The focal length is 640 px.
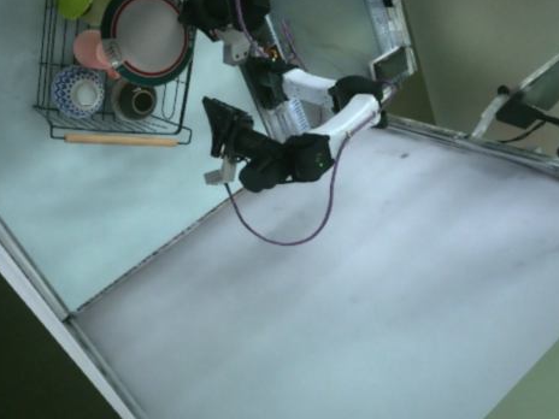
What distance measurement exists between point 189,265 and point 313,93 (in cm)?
55.8

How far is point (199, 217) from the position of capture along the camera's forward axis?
172.8 centimetres

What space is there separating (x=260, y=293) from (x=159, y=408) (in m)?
0.344

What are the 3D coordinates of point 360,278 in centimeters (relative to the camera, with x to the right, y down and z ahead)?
(17.8, 15.2, 140.4)

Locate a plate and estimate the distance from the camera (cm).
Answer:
(152, 7), 123.7 cm

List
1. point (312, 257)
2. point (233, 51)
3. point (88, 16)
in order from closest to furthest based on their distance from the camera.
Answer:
point (233, 51)
point (88, 16)
point (312, 257)

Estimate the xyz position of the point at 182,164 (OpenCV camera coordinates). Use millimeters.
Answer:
(-253, -118, 1648)

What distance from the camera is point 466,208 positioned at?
146.9 cm

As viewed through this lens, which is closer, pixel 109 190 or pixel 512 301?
pixel 512 301

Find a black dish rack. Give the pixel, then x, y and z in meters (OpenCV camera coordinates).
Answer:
(87, 140), at (-0.389, -0.140, 1.272)

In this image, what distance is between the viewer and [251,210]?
177.0 centimetres

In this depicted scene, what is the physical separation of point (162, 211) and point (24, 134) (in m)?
0.407

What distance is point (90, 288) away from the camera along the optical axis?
159.9cm

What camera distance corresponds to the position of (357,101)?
1.308 meters

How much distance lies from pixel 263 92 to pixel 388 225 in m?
0.497

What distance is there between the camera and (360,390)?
1.170 meters

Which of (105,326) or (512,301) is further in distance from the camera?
(105,326)

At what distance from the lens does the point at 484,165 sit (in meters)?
1.574

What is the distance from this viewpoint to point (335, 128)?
1.233m
